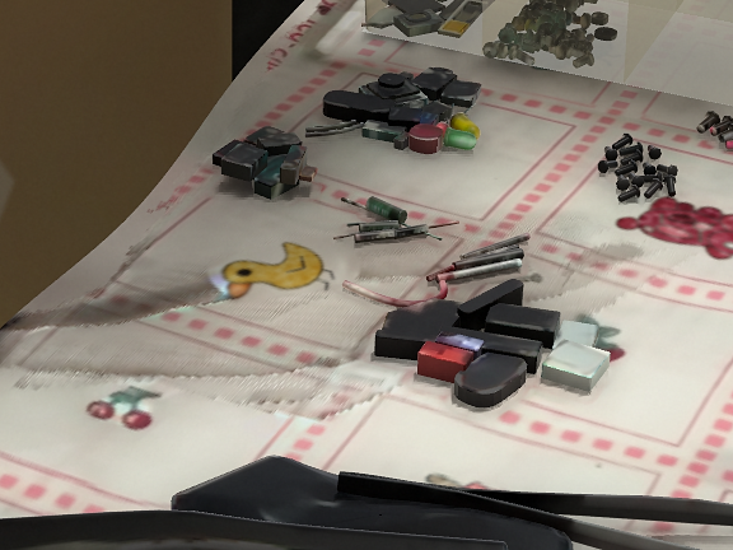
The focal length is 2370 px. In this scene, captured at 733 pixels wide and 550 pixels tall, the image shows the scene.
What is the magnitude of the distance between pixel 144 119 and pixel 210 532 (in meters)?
1.324

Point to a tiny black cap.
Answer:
(491,373)

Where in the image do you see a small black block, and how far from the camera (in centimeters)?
(491, 343), 55.8 centimeters

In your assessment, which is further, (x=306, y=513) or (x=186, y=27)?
(x=186, y=27)

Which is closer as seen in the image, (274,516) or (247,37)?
(274,516)

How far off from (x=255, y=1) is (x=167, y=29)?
70.0 centimetres

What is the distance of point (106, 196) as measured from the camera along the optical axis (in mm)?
1837

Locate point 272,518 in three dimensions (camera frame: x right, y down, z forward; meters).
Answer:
(-0.019, 0.051, 0.493)

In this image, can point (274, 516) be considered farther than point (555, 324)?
No

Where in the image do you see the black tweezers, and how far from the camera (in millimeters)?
(717, 513), 502 millimeters

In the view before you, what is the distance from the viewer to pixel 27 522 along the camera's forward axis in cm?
48.4

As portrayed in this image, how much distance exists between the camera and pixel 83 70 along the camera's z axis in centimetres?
178.0

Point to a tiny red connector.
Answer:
(457, 360)

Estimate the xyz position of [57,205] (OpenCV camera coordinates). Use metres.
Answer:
(-0.241, -0.054, 1.856)

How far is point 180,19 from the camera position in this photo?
172.9 cm

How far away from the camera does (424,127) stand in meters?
0.651

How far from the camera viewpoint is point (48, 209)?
1.861 metres

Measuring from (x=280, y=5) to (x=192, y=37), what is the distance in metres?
0.700

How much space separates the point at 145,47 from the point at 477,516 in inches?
50.74

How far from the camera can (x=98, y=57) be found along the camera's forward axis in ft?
5.806

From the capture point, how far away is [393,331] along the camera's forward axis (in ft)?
1.839
